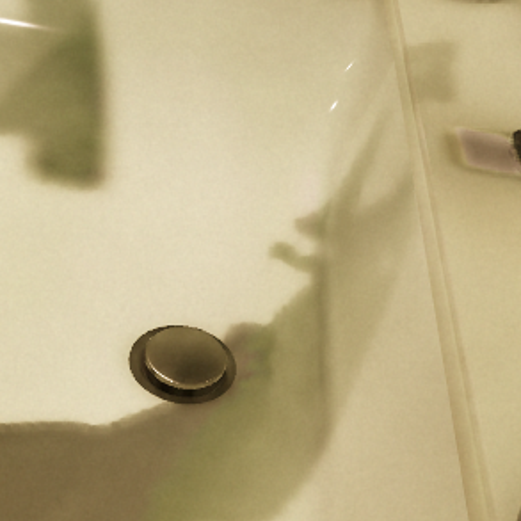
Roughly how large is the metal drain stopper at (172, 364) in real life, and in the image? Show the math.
Actual span ~ 6.3 cm
Edges: (129, 364), (236, 364)
Span in pixels = 236 - 129 = 107 px
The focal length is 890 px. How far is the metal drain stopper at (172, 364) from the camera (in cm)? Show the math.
Depth = focal length * actual span / span in pixels = 890 * 6.3 / 107 = 52.4 cm
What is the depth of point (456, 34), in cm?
54.8
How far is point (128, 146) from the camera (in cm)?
65.5
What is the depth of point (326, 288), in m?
0.556
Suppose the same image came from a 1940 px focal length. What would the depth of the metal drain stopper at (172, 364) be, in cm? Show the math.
Depth = focal length * actual span / span in pixels = 1940 * 6.3 / 107 = 114.2 cm
